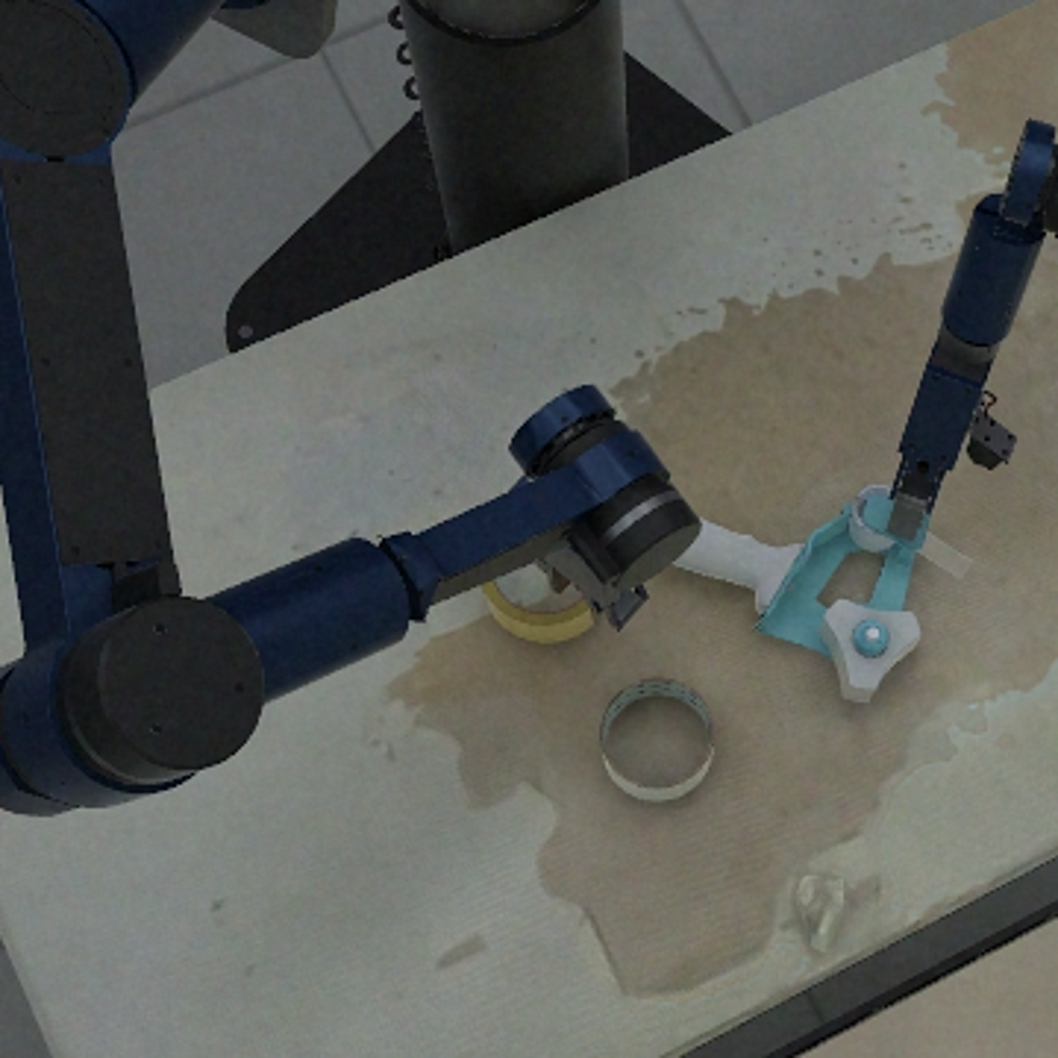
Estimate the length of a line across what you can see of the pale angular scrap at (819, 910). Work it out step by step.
Real size: about 5.3 cm
Edges: (819, 875), (819, 951)
Size in pixels = 951 - 875 = 76 px
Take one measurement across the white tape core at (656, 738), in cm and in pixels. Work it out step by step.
Real size: about 9.0 cm
Edges: (656, 675), (656, 802)
Size in pixels = 802 - 675 = 127 px
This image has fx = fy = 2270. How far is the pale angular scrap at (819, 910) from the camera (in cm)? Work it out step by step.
Distance = focal length * real size / size in pixels = 2270 * 5.3 / 76 = 158.3 cm
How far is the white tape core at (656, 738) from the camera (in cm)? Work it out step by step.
Distance = focal length * real size / size in pixels = 2270 * 9.0 / 127 = 160.9 cm
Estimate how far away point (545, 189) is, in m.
1.761
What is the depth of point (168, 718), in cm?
93.4
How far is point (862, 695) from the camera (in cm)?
164.1
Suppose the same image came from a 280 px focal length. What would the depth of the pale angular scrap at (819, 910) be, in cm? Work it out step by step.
Distance = focal length * real size / size in pixels = 280 * 5.3 / 76 = 19.5 cm
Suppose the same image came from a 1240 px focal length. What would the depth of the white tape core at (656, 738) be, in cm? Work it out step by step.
Distance = focal length * real size / size in pixels = 1240 * 9.0 / 127 = 87.9 cm
